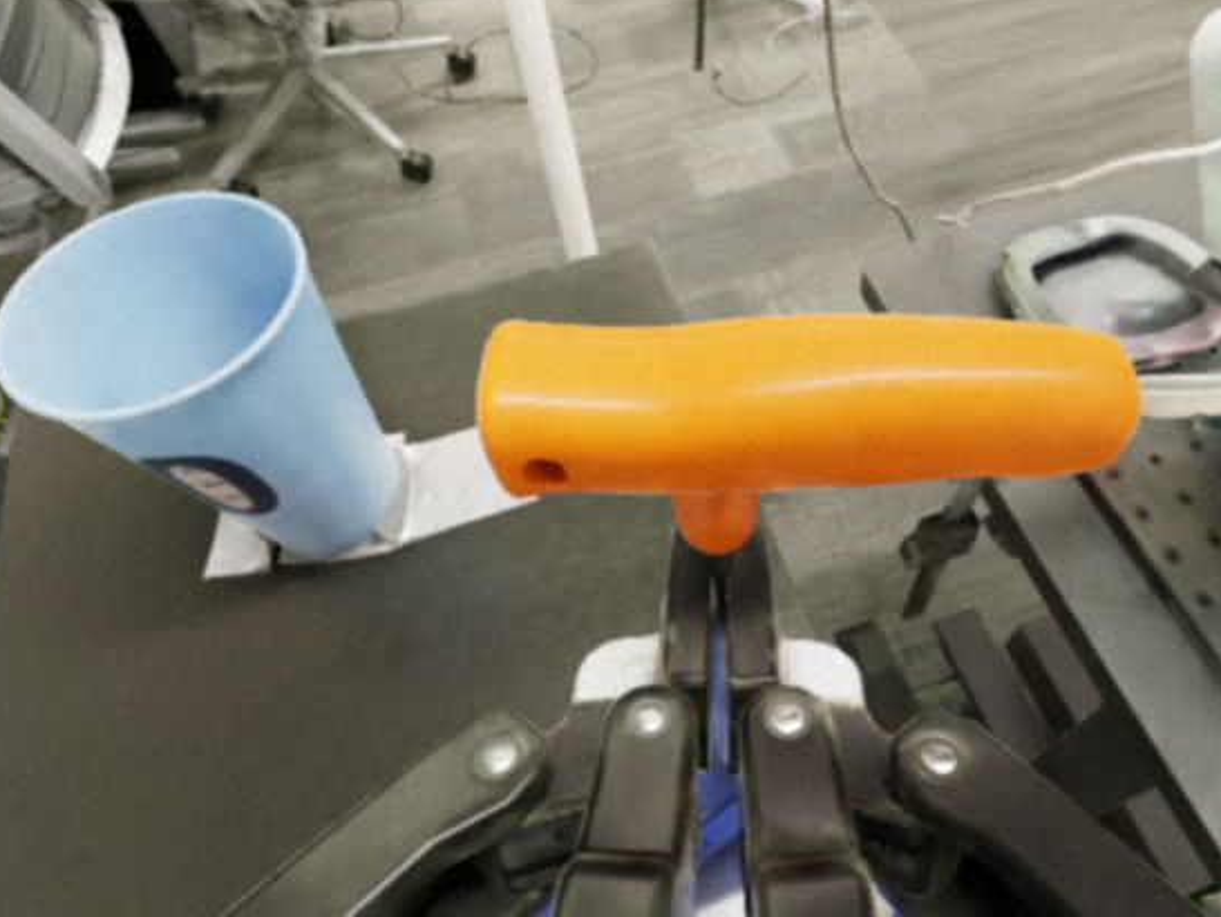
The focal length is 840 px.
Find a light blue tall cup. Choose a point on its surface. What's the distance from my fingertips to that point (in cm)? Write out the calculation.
Where the fingertips would meet: pixel (719, 557), depth ≈ 15.2 cm
Light blue tall cup: pixel (155, 367), depth ≈ 30.5 cm
Forward = object depth - fingertip depth = 30.5 - 15.2 = 15.3 cm
Right of the fingertips ≈ -20.6 cm
Down from the fingertips ≈ -4.6 cm
Straight-line distance = √(forward² + right² + down²) = √(15.3² + (-20.6)² + (-4.6)²) = 26.1 cm
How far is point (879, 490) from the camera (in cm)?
146.0
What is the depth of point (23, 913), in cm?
28.8
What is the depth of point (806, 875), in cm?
8.6
